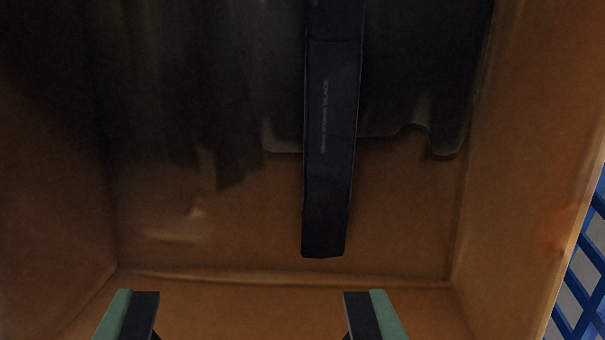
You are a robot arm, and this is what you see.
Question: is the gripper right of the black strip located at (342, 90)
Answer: No.

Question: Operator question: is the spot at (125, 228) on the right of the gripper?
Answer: No.

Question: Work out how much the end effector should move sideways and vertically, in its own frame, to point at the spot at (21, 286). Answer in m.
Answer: 0.154m to the left, 0.112m down.

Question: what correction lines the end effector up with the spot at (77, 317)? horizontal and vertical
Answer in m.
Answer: 0.139m to the left, 0.174m down.

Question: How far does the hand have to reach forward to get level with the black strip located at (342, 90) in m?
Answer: 0.296m.

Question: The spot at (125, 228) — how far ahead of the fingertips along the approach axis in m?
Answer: 0.342m.

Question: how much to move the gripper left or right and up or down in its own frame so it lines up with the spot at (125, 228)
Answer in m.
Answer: 0.115m to the left, 0.143m down.

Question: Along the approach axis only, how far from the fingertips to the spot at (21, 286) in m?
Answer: 0.196m.

